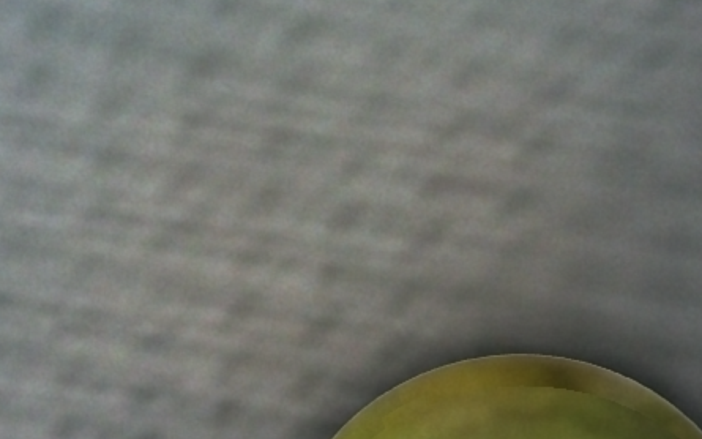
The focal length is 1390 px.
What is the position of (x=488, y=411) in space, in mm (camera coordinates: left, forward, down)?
(-18, 183, 25)

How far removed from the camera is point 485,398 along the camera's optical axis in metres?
0.183

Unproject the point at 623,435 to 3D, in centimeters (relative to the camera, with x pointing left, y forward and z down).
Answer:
(-3.6, 18.3, 2.8)

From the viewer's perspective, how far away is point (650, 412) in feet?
0.606

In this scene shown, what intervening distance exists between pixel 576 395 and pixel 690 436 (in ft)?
0.055

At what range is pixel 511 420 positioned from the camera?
183 millimetres

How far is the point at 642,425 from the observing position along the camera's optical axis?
0.183m

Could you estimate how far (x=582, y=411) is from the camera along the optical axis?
0.183 m

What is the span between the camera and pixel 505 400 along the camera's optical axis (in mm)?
183

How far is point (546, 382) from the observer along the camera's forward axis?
18.4cm

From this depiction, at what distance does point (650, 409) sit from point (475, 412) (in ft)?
0.077

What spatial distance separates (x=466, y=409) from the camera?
0.183 m

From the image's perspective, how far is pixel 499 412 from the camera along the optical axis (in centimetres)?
18.3

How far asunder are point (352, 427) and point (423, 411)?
0.011 metres

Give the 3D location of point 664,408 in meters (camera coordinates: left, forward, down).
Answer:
(-0.042, 0.187, 0.025)
